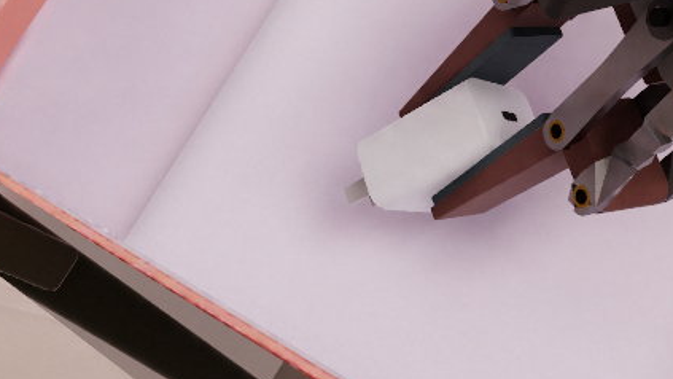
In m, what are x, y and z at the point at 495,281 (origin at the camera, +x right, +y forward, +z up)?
(0.056, 0.350, -0.032)

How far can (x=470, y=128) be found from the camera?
0.291 m

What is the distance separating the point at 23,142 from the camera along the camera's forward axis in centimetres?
34.6

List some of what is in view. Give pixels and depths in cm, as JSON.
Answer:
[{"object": "small white charger", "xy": [417, 155], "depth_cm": 30.2}]

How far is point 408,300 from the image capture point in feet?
1.177

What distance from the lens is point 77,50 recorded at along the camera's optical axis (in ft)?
1.146

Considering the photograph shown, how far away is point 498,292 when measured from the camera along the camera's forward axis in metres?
0.348

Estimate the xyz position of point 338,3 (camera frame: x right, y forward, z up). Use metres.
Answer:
(0.001, 0.419, 0.077)

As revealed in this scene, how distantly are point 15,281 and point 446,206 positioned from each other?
0.703ft

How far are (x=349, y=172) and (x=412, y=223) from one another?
3.5 cm

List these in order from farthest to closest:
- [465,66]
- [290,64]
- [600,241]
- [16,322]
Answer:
[290,64] > [600,241] > [465,66] > [16,322]

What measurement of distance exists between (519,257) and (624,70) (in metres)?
0.125

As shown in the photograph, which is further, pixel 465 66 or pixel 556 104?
pixel 556 104

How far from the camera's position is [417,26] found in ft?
1.315

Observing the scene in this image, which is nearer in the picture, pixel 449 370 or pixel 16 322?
pixel 16 322

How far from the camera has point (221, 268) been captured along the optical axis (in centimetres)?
39.0

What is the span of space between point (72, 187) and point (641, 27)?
0.224 metres

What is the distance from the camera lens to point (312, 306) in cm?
37.1
